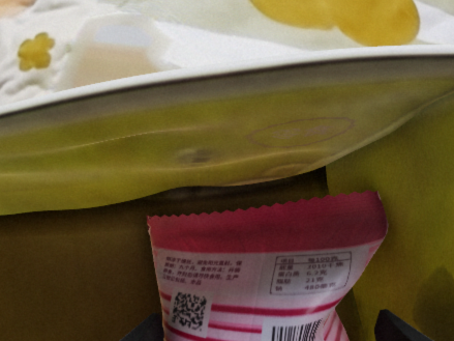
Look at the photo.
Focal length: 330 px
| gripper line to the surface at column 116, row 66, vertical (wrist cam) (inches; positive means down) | -3.3 |
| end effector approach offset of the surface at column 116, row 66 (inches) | 12.0 |
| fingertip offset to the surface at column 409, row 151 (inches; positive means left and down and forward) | (-2.0, -2.9, 0.5) |
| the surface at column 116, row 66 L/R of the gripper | left |
